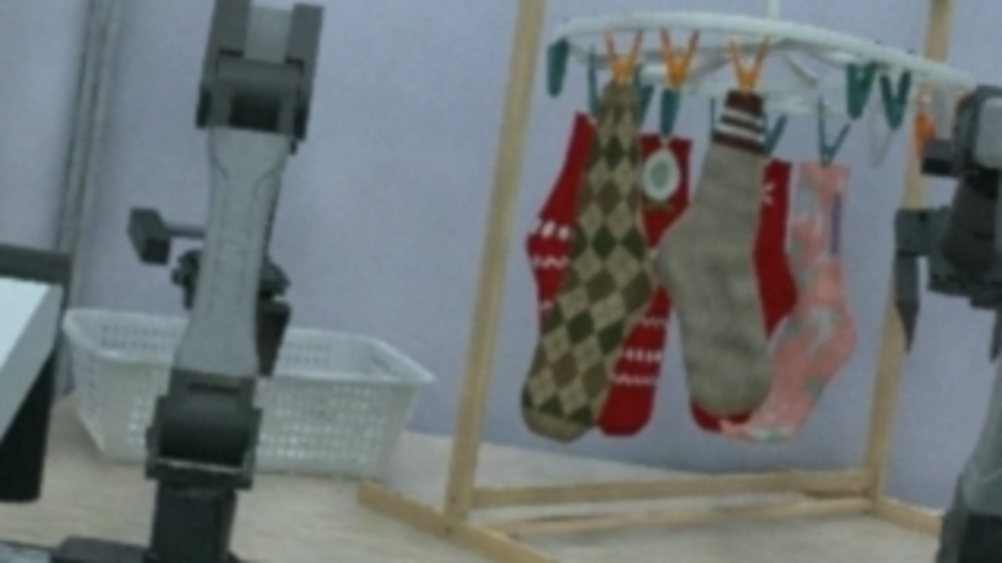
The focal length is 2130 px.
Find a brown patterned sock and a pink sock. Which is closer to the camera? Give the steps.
Brown patterned sock: at (583, 324), depth ≈ 193.0 cm
Pink sock: at (820, 194), depth ≈ 226.2 cm
Depths: 193.0 < 226.2
Closer to the camera: brown patterned sock
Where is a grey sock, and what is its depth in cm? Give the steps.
Pixel: (712, 298)
Edges: (708, 146), (717, 417)
Size in pixels = sqrt((717 - 708)^2 + (417 - 146)^2) = 271 px
Physical size ≈ 23.8 cm
Distance from the camera = focal length * physical size / size in pixels = 2130 * 23.8 / 271 = 187.1 cm
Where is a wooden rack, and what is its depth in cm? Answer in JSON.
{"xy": [415, 513], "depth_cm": 192.5}
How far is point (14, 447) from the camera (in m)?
1.052
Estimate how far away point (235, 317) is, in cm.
164.4
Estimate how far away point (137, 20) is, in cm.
242.7
